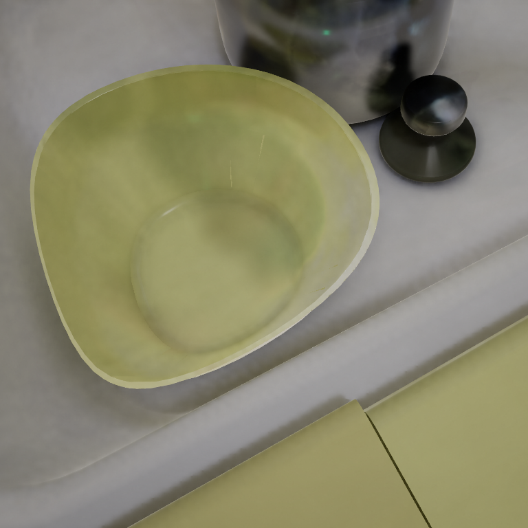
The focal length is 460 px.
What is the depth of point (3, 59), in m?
0.374
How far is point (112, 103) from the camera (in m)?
0.288
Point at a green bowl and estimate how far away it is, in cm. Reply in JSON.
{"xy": [126, 193], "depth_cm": 31.6}
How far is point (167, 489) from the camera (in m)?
0.129
